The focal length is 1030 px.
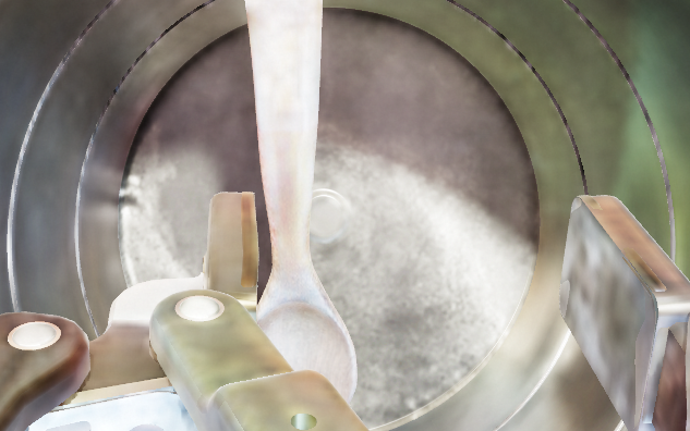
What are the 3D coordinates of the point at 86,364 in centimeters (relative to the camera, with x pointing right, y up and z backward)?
(-2.9, -1.7, -11.4)

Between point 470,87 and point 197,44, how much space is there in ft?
0.37

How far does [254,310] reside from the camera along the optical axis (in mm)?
130

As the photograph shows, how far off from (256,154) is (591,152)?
13.3 centimetres

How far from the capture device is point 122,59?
352 mm

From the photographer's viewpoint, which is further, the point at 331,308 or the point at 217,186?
the point at 217,186

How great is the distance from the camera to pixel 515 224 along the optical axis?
0.42 meters

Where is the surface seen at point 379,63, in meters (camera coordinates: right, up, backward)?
(0.014, 0.062, -0.419)

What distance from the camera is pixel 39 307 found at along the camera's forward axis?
32.9 centimetres

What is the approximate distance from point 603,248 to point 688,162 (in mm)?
162

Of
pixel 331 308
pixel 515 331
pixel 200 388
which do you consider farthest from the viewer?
pixel 515 331

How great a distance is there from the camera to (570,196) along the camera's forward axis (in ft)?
1.28

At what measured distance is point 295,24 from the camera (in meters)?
0.26

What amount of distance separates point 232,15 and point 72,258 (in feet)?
0.37

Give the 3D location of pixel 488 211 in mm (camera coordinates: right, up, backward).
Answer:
(58, 2, -423)

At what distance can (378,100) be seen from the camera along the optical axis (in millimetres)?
420

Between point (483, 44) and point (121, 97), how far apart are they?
5.43 inches

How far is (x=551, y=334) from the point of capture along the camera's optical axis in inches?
15.29

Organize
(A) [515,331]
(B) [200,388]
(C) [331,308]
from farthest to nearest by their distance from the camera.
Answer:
(A) [515,331] → (C) [331,308] → (B) [200,388]

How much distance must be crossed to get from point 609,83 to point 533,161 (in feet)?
0.30

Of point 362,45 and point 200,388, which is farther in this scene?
point 362,45

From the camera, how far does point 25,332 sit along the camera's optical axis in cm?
11.2

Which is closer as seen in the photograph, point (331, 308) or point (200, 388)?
point (200, 388)
